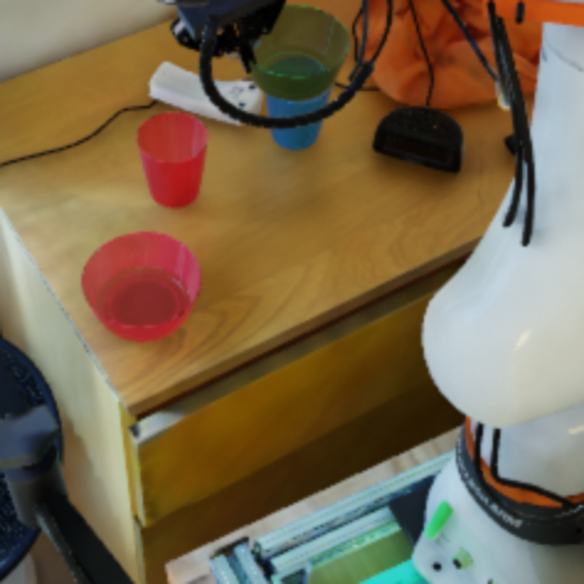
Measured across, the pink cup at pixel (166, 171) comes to 7 centimeters.
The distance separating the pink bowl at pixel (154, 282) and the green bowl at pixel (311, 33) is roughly 34 centimeters.
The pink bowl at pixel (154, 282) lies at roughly 116 centimeters from the camera.
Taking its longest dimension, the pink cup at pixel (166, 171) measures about 10 centimeters.
